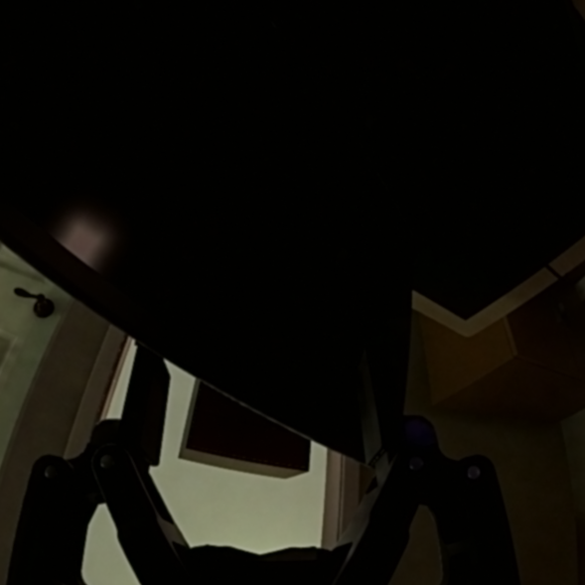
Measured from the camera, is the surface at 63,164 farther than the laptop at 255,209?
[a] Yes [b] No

[b]

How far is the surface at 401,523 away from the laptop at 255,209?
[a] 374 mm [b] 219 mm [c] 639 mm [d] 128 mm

[d]

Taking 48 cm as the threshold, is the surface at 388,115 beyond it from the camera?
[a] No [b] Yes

[a]

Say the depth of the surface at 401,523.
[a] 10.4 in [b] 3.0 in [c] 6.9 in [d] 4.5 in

[b]

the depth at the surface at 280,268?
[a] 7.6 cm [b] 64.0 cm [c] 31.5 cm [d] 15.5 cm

[d]

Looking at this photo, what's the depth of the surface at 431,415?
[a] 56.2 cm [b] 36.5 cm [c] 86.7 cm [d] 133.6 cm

[d]

